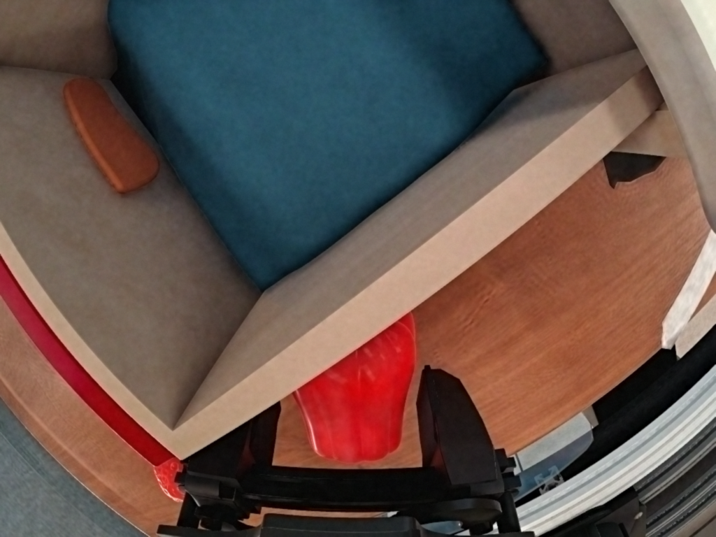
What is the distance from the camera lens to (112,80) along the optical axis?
0.096m

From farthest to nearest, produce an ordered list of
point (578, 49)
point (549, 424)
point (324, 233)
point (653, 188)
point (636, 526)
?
point (636, 526), point (549, 424), point (653, 188), point (324, 233), point (578, 49)

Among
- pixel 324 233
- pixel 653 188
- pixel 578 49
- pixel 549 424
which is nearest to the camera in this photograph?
pixel 578 49

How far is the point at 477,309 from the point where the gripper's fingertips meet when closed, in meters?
0.057

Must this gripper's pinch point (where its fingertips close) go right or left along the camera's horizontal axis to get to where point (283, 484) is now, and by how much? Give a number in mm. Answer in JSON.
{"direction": "left", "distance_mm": 17}

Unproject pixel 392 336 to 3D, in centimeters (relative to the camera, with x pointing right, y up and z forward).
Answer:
(1.0, -1.9, 9.7)

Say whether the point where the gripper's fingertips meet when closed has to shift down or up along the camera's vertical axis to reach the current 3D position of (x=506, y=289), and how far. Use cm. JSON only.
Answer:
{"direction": "up", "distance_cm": 3.3}

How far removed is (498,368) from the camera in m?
0.142

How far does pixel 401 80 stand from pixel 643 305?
0.156 meters

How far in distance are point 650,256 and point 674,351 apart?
41.7 cm

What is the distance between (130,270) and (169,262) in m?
0.014

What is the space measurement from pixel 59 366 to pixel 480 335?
139 mm

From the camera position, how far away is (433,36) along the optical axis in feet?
0.202

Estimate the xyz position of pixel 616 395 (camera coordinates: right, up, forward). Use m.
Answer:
(0.360, -0.177, 0.378)

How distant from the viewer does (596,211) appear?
11.9 cm

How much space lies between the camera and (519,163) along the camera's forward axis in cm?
3.6

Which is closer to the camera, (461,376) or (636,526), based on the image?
(461,376)

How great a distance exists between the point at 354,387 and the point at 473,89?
8.1cm

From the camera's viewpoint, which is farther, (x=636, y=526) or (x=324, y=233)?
(x=636, y=526)

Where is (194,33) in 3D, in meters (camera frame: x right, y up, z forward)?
(-0.038, 0.055, 0.063)

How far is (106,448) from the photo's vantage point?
6.93 inches

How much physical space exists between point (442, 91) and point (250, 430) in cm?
9.9

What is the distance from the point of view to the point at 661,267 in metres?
0.125

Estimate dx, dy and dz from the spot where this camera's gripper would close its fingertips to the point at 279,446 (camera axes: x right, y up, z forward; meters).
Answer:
(-0.037, -0.050, 0.039)

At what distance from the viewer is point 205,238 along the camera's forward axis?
98mm

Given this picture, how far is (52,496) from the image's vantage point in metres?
0.190

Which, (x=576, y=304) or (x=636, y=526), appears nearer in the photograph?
(x=576, y=304)
